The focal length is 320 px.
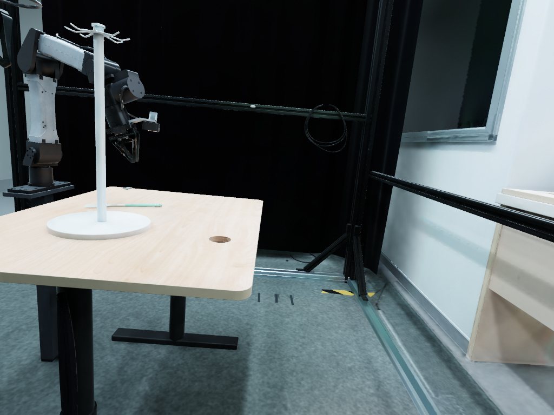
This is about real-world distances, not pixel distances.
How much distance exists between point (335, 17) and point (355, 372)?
82.35 inches

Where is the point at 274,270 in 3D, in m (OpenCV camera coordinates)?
(-0.015, 0.400, 2.028)

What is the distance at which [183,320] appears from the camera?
1.274 meters

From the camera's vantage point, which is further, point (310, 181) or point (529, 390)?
point (310, 181)

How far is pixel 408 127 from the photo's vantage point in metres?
2.189

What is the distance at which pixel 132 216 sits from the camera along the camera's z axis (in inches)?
31.77

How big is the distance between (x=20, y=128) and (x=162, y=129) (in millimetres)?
782

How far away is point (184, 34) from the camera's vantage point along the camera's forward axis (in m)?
2.125

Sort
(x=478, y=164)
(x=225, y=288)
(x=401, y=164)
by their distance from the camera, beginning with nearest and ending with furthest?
(x=225, y=288) → (x=478, y=164) → (x=401, y=164)

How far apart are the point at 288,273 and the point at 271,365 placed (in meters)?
0.815

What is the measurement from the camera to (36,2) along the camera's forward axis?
1.792 ft

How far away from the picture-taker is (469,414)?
1.065 m

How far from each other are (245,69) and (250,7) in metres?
0.383

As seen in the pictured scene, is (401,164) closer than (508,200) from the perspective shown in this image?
No

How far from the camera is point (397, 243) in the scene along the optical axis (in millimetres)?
2211

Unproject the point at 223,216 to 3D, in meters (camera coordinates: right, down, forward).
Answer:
(-0.156, 0.028, 0.934)

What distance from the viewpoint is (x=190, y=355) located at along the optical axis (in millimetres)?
1229
